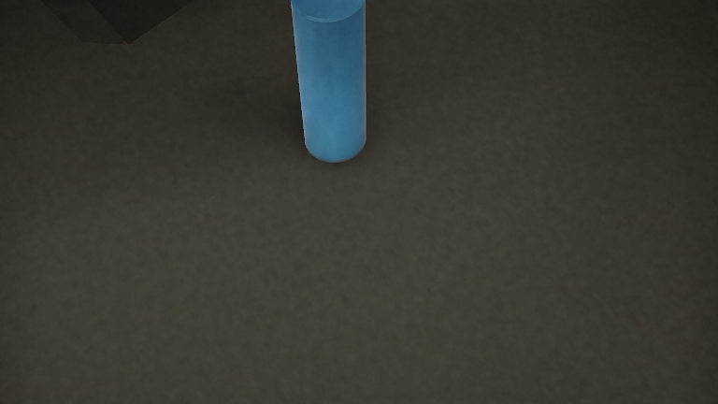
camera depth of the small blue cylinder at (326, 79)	7.2 inches
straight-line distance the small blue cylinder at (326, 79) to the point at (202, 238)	2.0 inches
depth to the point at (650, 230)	7.8 inches
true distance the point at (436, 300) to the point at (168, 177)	3.0 inches
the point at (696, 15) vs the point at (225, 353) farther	the point at (696, 15)
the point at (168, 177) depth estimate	8.2 inches
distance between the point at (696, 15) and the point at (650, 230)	3.1 inches
